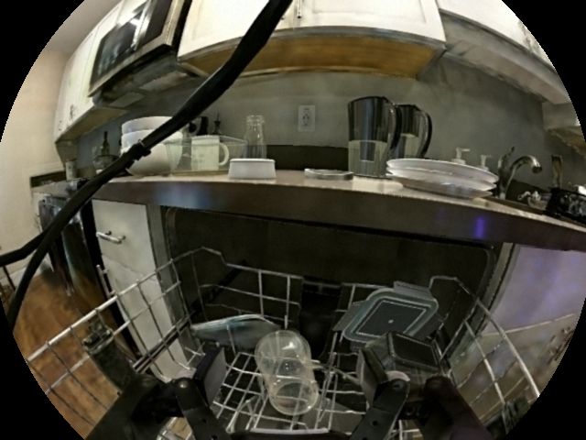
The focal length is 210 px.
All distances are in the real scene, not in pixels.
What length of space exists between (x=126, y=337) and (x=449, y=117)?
1514mm

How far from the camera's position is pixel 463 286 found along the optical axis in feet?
0.822

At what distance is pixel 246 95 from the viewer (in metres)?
0.823

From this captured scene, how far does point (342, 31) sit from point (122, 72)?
95.9cm

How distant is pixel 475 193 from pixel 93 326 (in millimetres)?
545

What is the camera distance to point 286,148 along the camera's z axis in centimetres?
82.0

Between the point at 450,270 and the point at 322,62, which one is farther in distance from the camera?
the point at 322,62

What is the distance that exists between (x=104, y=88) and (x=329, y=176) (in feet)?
4.187

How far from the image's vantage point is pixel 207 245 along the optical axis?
0.475 metres

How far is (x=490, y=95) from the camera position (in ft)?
1.722

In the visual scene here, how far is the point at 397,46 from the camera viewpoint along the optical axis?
0.442m

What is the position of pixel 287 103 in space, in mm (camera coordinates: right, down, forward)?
(-25, -496, 792)

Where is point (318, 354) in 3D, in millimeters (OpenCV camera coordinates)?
(48, 257, 342)

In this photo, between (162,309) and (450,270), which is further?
(162,309)

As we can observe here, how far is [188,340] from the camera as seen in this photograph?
42.5 centimetres

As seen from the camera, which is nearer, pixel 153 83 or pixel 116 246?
pixel 116 246

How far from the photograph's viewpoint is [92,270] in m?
0.412

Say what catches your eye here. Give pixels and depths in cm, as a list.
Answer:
- plate (443, 188): 22.7 cm
- pitcher (372, 147): 56.6 cm
- clear glass (296, 374): 17.6 cm
- dishwasher rack (103, 355): 14.7 cm
